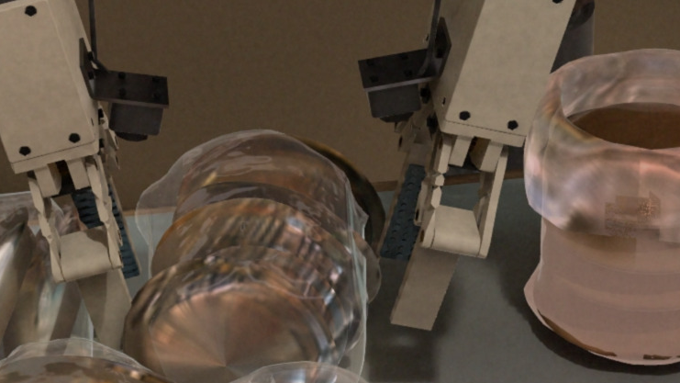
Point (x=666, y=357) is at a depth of one hundred twenty-three centimetres.
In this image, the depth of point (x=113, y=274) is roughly one hundred seventeen centimetres.
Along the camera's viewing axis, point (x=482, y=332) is one hundred twenty-eight centimetres out.
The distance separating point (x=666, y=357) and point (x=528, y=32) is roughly twenty centimetres.
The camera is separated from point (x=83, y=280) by one hundred seventeen centimetres.
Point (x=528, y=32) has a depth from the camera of one hundred twelve centimetres.
